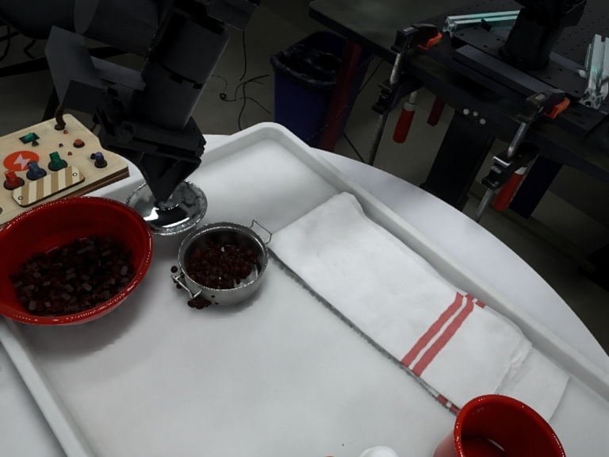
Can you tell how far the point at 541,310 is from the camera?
60.2 cm, roughly.

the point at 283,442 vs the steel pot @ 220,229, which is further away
The farther one is the steel pot @ 220,229.

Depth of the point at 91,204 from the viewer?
It's roughly 54.3 cm from the lens.

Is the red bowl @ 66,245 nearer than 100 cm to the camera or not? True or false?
True.

